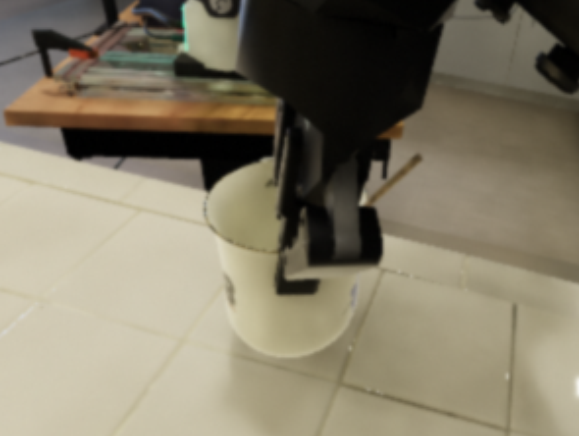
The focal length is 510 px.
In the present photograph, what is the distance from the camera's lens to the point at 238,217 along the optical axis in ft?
1.08

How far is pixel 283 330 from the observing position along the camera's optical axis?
300 mm

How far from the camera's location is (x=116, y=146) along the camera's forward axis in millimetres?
902

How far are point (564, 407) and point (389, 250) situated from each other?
18.3 cm

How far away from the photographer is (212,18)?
32.37 inches

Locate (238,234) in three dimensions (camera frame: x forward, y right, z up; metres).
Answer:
(0.337, -0.028, -0.009)

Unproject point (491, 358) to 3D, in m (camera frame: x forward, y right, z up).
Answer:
(0.349, 0.144, -0.100)

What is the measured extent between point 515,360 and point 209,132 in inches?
25.30

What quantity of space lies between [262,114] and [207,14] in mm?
175

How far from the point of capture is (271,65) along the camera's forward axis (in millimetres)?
168

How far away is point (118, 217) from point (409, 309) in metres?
0.27

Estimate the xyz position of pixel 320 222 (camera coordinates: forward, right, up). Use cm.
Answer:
(17.9, 1.2, -0.1)

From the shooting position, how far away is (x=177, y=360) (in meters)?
0.37

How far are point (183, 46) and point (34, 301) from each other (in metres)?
0.61

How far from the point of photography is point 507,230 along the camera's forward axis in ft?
6.00

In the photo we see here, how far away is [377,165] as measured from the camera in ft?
7.22

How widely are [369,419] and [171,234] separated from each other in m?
0.23

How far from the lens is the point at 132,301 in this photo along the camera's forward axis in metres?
0.41
